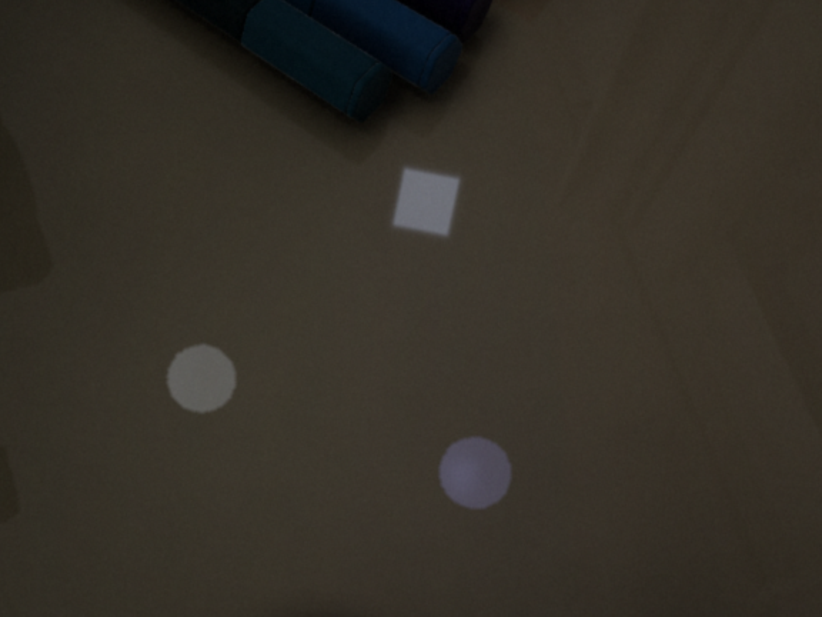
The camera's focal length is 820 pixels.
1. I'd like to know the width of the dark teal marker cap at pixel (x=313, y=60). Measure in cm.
1.0
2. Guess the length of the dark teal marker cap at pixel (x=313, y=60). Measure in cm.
2.8
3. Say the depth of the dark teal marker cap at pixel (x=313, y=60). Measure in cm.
14.0
